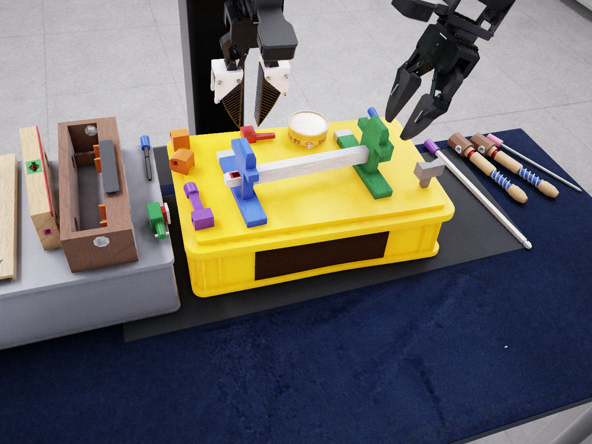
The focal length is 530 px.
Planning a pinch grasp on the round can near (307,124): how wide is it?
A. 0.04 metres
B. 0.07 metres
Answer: B
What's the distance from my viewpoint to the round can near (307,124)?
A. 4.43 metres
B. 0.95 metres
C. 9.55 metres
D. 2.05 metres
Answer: B
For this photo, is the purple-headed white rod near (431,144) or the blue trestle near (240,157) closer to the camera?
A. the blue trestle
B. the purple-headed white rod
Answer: A
